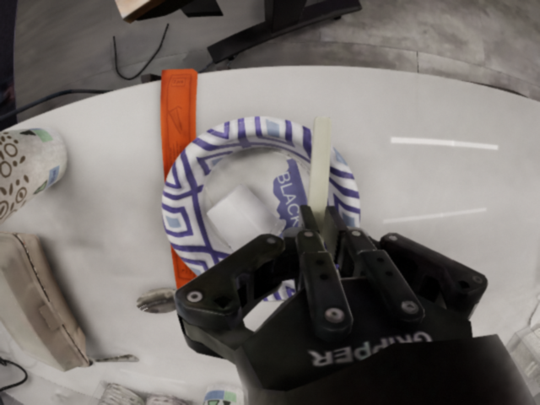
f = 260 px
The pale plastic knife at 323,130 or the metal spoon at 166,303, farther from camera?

the metal spoon

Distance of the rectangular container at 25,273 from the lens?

0.196m

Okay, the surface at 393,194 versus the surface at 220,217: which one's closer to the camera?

the surface at 220,217

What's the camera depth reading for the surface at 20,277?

0.190m

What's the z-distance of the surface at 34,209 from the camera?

0.223m

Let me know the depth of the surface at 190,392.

0.349m

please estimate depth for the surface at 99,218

0.228m

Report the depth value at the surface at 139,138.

0.201m

